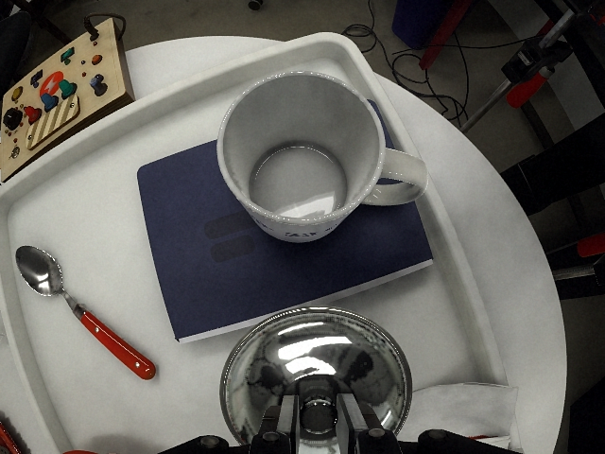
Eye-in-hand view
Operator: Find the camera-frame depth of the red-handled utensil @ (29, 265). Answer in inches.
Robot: 9.2 inches
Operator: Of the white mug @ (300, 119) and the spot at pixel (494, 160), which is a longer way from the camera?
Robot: the spot at pixel (494, 160)
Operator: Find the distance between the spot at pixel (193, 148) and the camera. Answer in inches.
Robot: 9.4 inches
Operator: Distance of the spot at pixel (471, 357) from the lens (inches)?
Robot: 9.4 inches
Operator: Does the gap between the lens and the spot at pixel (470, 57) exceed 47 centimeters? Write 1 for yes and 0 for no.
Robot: 1
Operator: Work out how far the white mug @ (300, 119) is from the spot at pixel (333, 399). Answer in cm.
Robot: 16.6 centimeters
